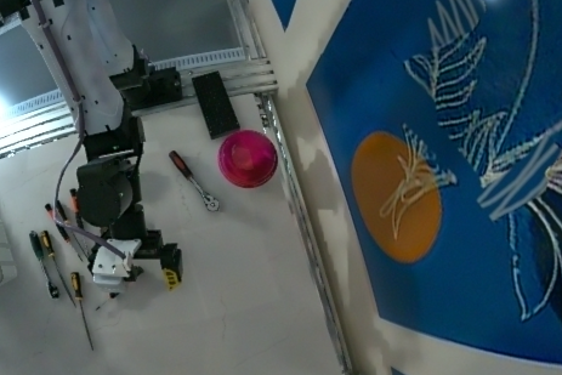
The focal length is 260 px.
the black bar at [215, 89] breadth	63 millimeters.
the black bar at [215, 89] observed depth	538 millimeters.
the ratchet wrench at [51, 290] z-depth	336 millimeters.
real distance the ratchet wrench at [51, 290] to the black bar at [215, 89]	561 millimeters.
